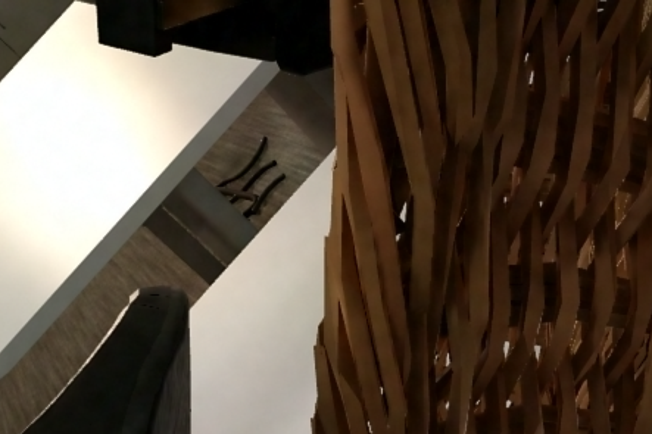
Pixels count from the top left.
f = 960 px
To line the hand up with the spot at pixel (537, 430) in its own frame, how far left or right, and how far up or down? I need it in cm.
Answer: Left: 0.1 centimeters, down: 1.9 centimeters
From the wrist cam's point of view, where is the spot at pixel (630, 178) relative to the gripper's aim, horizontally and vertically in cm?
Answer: Right: 0.6 centimeters, up: 1.9 centimeters
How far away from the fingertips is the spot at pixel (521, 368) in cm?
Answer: 1.2 centimeters
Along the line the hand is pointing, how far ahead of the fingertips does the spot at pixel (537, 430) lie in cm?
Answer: 0.6 centimeters
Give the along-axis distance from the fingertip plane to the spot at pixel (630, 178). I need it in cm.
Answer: 1.0 centimeters
